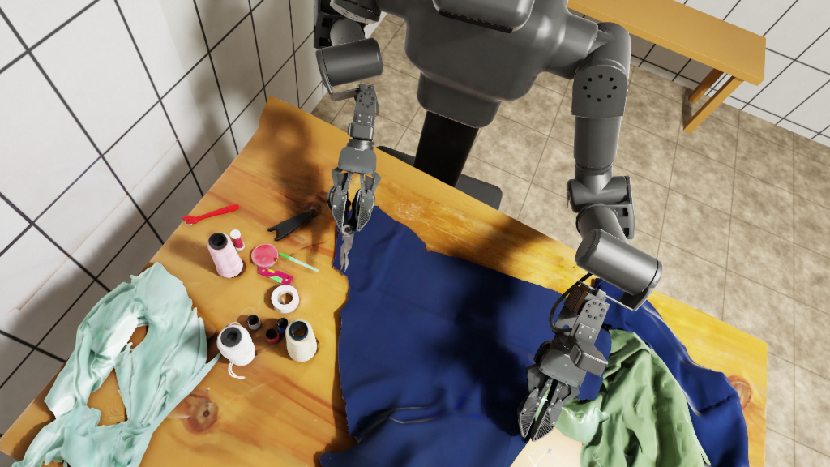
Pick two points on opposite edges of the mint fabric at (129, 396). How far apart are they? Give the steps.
Real span ≈ 20.3 cm
Edge pixels: (71, 354), (162, 421)
Span in the image = √((162 − 71)² + (421 − 354)²) = 113 px
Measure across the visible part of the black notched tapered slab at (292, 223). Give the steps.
Real span ≈ 8.7 cm
Edge pixels: (278, 232), (311, 212)
Span in the image = √((311 − 278)² + (232 − 212)²) = 39 px
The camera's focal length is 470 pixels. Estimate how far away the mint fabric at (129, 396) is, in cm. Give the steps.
Distance = focal length × real span ÷ span in the image = 470 × 20.3 ÷ 113 = 84.4 cm
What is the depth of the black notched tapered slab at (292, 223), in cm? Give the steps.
Distance = focal length × real span ÷ span in the image = 470 × 8.7 ÷ 39 = 104.8 cm
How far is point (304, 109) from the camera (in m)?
2.196
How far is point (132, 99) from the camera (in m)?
1.172
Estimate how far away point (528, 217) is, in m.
2.195
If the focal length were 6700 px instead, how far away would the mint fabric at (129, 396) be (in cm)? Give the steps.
Distance = focal length × real span ÷ span in the image = 6700 × 20.3 ÷ 113 = 1203.6 cm
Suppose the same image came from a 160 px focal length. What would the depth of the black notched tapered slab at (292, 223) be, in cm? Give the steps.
Distance = focal length × real span ÷ span in the image = 160 × 8.7 ÷ 39 = 35.7 cm
